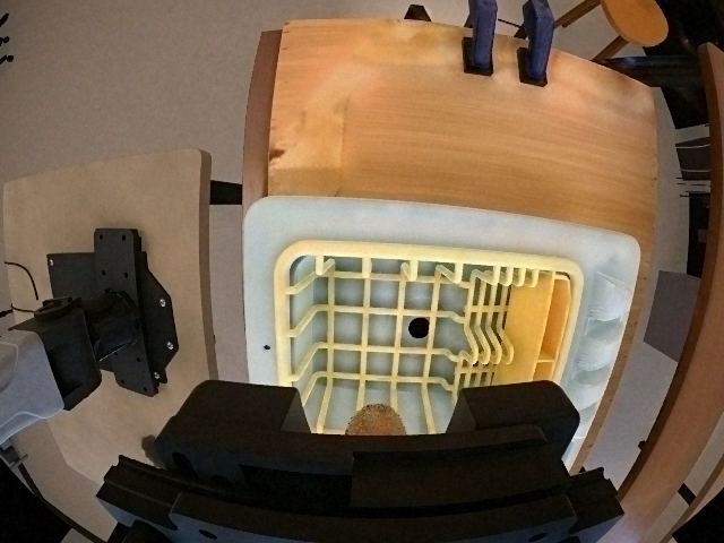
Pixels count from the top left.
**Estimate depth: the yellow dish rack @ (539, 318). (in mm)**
173

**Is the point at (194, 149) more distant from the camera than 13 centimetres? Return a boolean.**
True

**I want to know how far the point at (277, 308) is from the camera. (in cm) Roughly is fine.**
17

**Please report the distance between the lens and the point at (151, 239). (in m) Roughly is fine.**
0.29

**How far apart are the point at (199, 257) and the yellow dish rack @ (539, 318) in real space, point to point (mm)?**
293

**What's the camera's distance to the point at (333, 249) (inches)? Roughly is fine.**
7

